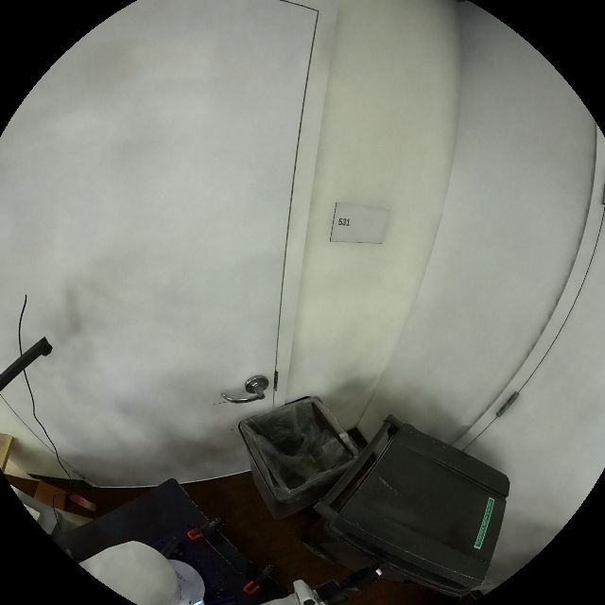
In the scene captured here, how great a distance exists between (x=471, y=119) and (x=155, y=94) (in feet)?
3.286

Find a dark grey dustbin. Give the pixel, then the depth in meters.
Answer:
(395, 518), 0.401 meters

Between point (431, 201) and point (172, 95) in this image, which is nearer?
point (172, 95)

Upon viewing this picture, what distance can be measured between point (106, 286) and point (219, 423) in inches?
27.33

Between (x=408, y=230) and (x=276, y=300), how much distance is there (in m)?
0.522

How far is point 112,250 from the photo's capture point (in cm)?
40.4

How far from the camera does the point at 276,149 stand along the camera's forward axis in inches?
17.91

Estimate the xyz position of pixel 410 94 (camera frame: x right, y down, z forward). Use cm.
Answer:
(33.6, -64.8, 48.1)

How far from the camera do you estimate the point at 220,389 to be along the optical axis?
75.4 centimetres

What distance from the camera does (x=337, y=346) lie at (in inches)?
35.60

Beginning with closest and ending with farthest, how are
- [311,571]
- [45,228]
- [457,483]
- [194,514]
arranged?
[45,228] < [194,514] < [457,483] < [311,571]

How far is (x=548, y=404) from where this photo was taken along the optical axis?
1.371 feet

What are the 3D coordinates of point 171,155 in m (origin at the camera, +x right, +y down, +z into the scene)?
(-0.268, -0.301, 0.369)

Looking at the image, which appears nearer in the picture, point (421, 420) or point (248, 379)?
point (248, 379)

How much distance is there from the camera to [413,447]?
60.4 cm

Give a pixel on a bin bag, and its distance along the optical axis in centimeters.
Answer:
(299, 466), 110.3 centimeters

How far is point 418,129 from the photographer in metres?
0.558

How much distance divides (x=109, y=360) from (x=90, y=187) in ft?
1.550

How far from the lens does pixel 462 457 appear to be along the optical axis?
536 millimetres
